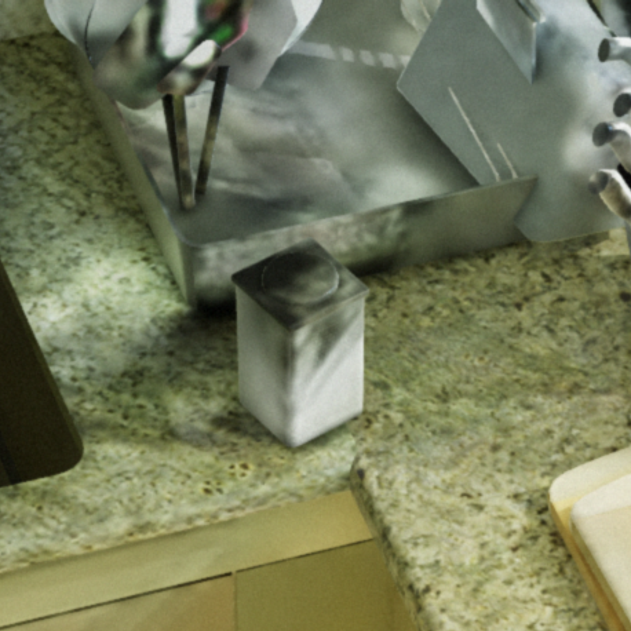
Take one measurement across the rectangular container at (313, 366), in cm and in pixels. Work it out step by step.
Real size ≈ 10.1 cm
Edges: (238, 366), (363, 366)
Apparent size = 363 - 238 = 125 px
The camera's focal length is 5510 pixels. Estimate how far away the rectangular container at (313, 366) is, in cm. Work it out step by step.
Depth = focal length * real size / apparent size = 5510 * 10.1 / 125 = 445.2 cm
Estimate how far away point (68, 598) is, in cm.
443.4
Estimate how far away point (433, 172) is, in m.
4.646
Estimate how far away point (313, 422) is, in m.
4.415
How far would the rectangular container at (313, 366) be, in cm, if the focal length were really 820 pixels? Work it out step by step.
Depth = focal length * real size / apparent size = 820 * 10.1 / 125 = 66.3 cm
